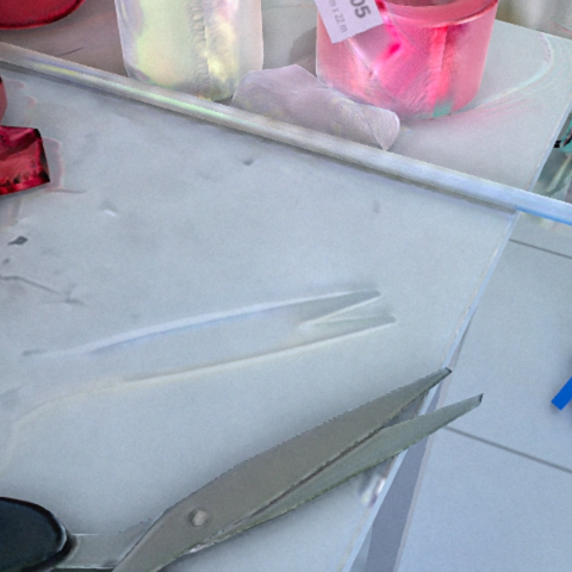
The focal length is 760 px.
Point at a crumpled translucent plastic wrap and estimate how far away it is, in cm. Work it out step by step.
Position in the image: (293, 82)
Edge pixels: (240, 79), (400, 125)
Span in pixels = √((400 - 240)² + (125 - 79)²) = 166 px
Actual span ≈ 6.7 cm
Distance = focal length · actual span / span in pixels = 760 · 6.7 / 166 = 30.7 cm
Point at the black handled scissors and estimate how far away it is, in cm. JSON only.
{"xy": [305, 465], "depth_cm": 20.2}
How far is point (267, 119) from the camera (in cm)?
30.1
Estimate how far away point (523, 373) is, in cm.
111.6
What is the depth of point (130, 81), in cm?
31.4
